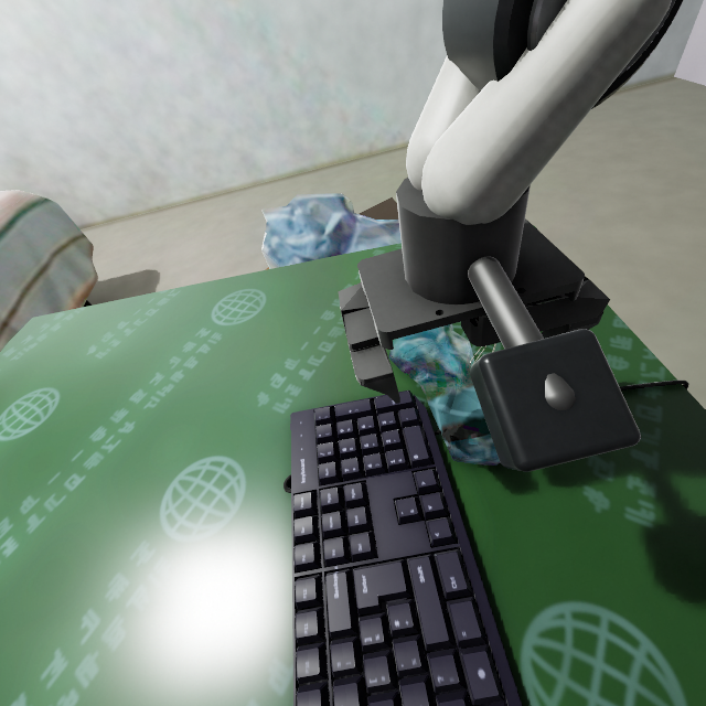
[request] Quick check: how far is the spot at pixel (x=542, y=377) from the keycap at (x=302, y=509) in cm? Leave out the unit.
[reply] 22
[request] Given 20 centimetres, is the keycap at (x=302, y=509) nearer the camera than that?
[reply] nope
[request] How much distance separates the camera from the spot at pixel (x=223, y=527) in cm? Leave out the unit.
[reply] 31
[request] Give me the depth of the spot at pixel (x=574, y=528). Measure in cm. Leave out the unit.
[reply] 26
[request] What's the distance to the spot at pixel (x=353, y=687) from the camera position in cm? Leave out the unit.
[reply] 21
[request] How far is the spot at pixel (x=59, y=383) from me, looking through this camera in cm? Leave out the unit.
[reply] 48
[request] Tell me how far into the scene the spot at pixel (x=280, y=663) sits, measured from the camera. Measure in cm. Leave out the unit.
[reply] 24
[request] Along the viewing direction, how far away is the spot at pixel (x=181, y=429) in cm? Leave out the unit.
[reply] 39
